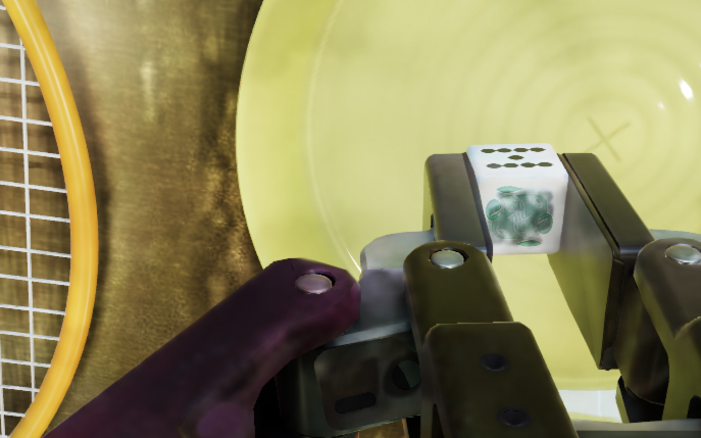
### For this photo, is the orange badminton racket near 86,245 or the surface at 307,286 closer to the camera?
surface at 307,286

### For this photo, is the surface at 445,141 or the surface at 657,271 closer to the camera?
surface at 657,271

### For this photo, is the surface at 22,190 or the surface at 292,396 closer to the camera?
surface at 292,396

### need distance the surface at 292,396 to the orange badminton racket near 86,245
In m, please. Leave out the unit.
0.142

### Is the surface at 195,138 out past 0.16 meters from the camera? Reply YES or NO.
YES

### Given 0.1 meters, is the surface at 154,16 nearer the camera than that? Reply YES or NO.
NO

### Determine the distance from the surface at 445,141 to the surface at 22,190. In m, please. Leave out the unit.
0.115

